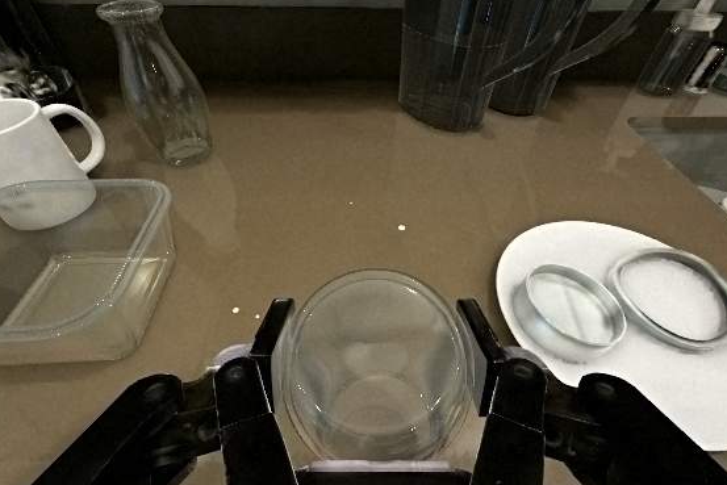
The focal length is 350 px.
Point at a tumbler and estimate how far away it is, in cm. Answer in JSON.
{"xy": [384, 387], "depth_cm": 9.9}
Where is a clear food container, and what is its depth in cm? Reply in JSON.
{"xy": [93, 241], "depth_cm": 31.5}
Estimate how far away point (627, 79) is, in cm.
64.6
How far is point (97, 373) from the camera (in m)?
0.251
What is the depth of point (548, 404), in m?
0.092
